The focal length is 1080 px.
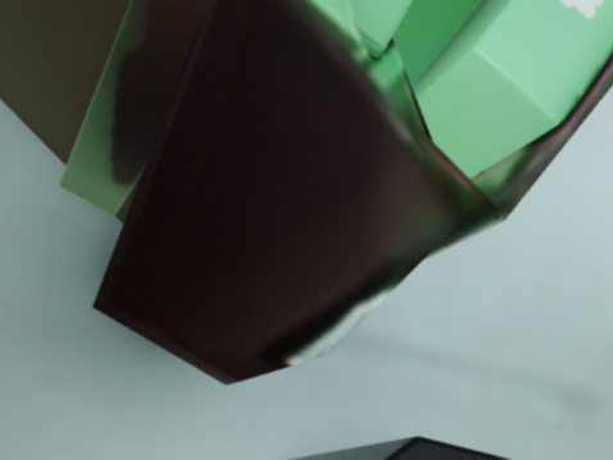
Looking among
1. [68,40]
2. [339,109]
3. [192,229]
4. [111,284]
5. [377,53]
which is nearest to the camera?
[111,284]

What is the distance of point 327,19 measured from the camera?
36.8 cm

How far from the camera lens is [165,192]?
0.252 metres

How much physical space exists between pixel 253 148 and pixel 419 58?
0.917 feet

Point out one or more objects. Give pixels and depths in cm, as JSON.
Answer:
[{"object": "carton", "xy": [318, 220], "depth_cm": 32.0}]

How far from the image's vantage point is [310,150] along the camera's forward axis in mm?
328

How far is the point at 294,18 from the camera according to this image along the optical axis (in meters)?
0.344

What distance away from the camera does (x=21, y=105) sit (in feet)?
2.226

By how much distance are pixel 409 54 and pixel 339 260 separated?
256 millimetres

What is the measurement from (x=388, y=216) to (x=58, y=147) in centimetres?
37.3

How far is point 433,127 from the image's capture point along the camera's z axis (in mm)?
502

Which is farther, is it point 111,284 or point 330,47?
point 330,47

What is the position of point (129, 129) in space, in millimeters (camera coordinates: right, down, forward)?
(-94, -53, 568)

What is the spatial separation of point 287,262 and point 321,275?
1.9 centimetres

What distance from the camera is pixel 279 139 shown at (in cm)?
31.1

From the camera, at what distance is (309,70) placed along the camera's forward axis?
0.343 m

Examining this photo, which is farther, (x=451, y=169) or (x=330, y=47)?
(x=451, y=169)

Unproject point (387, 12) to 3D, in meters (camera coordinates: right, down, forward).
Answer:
(0.030, -0.080, 0.396)
